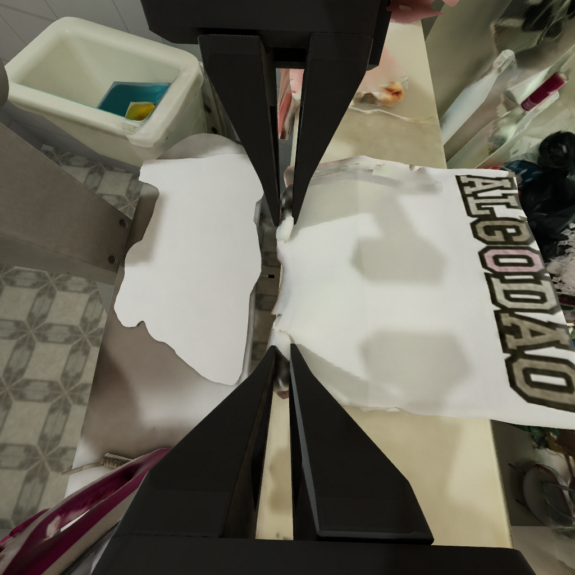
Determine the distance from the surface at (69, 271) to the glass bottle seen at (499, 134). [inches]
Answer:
about 53.4 in
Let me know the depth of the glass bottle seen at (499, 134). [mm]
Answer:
about 507 mm
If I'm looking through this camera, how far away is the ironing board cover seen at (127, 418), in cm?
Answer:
about 39.0 cm
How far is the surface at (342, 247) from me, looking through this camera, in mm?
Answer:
about 120 mm
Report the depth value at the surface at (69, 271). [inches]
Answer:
about 21.2 in
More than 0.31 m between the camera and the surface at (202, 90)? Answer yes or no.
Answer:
yes
